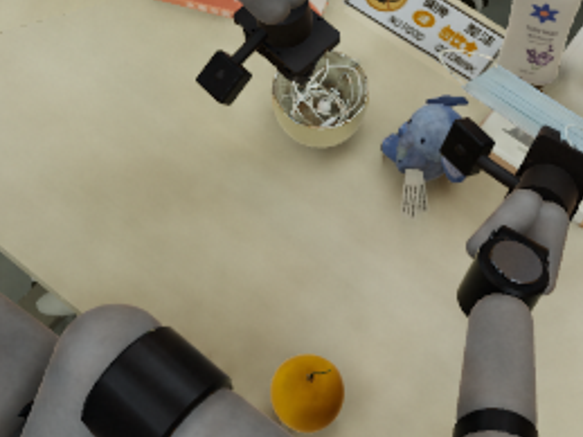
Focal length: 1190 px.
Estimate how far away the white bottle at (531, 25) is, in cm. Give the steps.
Physical size ≈ 6.9 cm
Edge pixels: (508, 19), (567, 35)
Size in the image = √((567 − 508)² + (35 − 19)²) = 61 px
Distance = focal length × physical size ÷ size in the image = 1190 × 6.9 ÷ 61 = 134.6 cm
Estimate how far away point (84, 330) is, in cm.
79.6
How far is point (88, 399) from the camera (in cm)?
77.9
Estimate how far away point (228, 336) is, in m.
1.26
